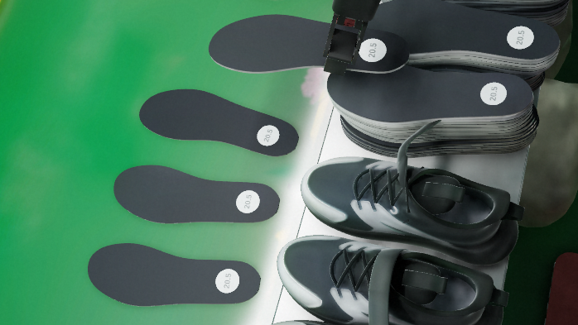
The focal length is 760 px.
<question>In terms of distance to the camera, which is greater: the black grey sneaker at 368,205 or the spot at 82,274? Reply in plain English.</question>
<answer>Of the two, the black grey sneaker at 368,205 and the spot at 82,274, the farther is the spot at 82,274.</answer>
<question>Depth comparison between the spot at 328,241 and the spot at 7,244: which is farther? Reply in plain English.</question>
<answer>Of the spot at 328,241 and the spot at 7,244, the more distant from the viewpoint is the spot at 7,244.</answer>
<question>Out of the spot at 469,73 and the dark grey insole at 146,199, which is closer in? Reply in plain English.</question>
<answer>From the camera's viewpoint, the closer of the spot at 469,73 and the dark grey insole at 146,199 is the spot at 469,73.</answer>
